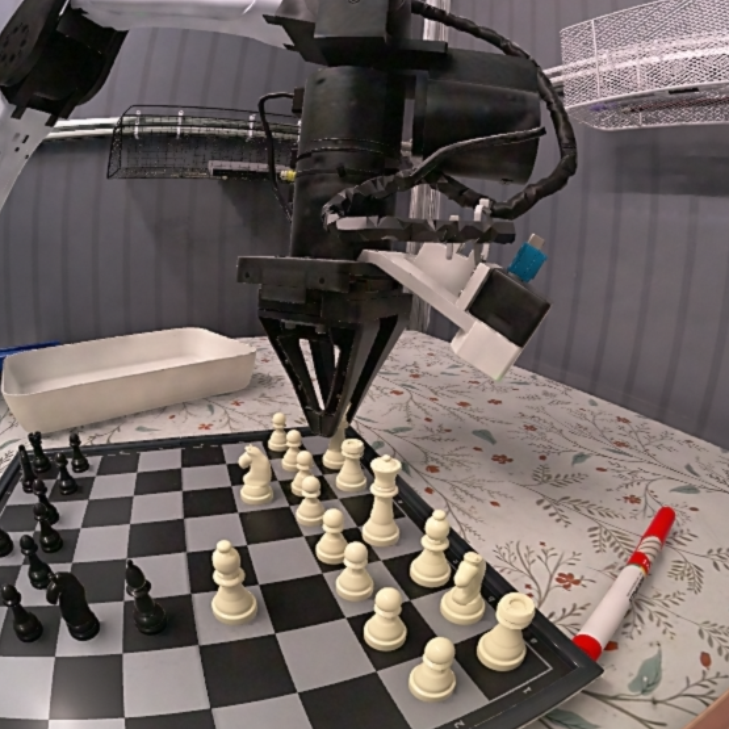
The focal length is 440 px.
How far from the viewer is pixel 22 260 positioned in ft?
1.861

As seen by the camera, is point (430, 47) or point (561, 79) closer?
point (430, 47)

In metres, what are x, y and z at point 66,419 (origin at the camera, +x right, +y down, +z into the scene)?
(-0.260, 0.045, 0.315)

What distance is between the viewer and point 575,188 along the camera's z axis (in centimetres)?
53.8

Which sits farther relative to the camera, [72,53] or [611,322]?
[611,322]

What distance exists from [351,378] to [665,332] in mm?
430

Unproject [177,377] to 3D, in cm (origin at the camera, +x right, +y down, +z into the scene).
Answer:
(-17.7, 1.1, 38.6)

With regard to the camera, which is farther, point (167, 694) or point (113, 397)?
point (113, 397)

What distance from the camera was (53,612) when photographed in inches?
4.71

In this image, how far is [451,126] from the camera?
0.621 feet

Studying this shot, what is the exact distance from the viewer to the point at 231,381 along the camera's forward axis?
1.427 ft

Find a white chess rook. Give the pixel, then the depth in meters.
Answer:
(499, 644), 0.118 meters

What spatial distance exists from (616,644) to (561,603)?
0.036 m

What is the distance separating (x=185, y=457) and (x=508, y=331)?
8.10 inches

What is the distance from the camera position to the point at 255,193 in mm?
717

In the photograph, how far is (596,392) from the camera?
53.7 cm

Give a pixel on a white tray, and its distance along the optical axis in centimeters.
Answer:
(61, 403), 30.7 centimeters

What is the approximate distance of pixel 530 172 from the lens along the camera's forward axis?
0.657ft

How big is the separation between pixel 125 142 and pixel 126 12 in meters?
0.480
